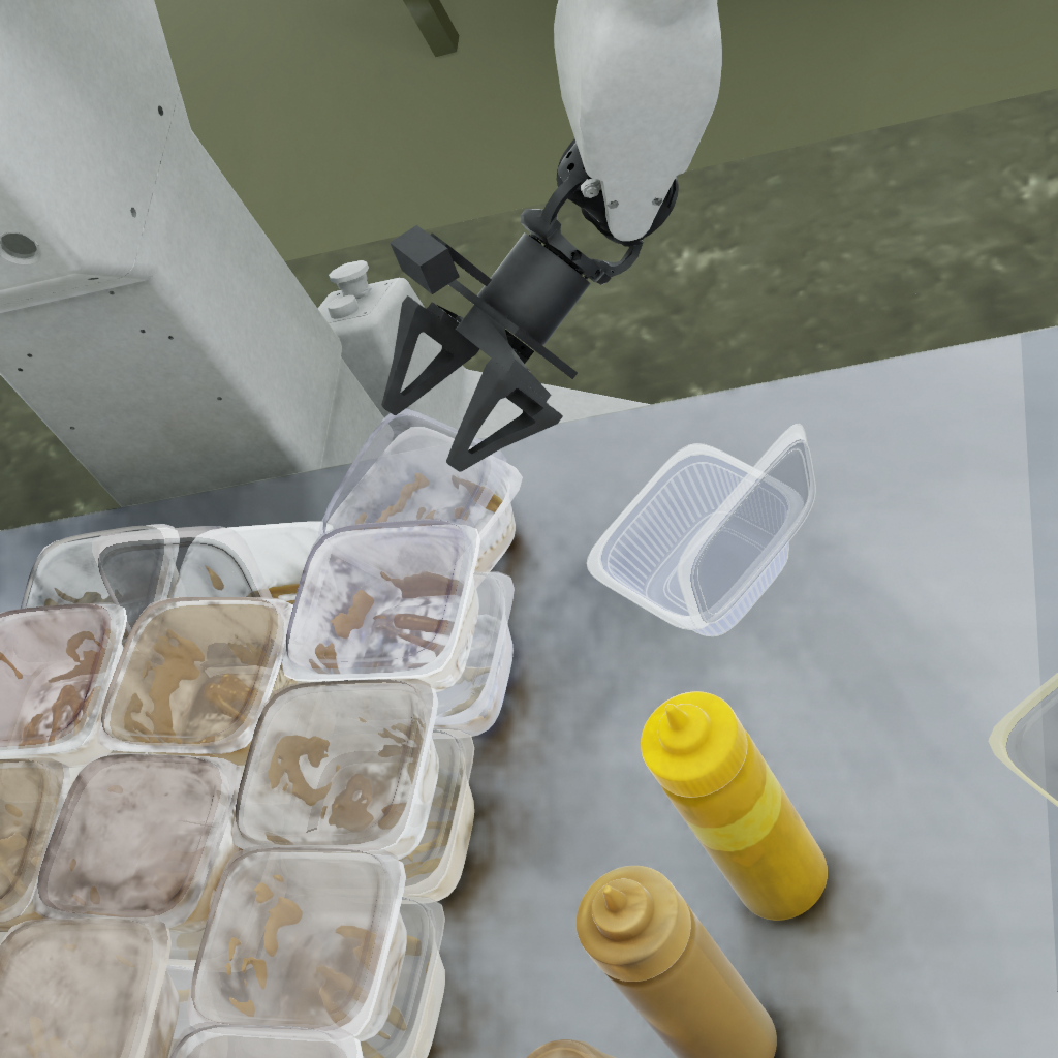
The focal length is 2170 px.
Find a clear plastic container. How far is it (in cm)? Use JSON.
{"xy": [741, 539], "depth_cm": 133.0}
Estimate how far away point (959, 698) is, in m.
1.34
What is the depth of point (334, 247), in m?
3.19
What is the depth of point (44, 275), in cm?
150.5
